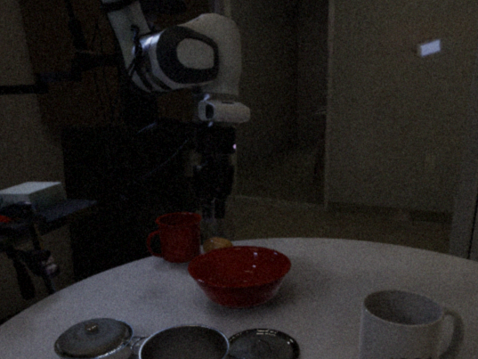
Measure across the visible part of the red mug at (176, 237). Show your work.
Physical size ≈ 10.1 cm
Opposite edges: (147, 236), (200, 238)
Size in pixels = √((200 − 147)² + (238 − 236)²) = 53 px
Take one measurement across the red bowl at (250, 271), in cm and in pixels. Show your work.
Physical size ≈ 13.8 cm
Opposite edges: (192, 277), (284, 277)
Size in pixels = 284 − 192 = 92 px
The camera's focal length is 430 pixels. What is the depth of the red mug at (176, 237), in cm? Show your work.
Depth = focal length × physical size ÷ size in pixels = 430 × 10.1 ÷ 53 = 81.9 cm
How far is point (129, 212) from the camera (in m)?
1.85
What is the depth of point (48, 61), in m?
1.83
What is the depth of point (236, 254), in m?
0.75
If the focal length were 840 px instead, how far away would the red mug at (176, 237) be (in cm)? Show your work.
Depth = focal length × physical size ÷ size in pixels = 840 × 10.1 ÷ 53 = 160.1 cm
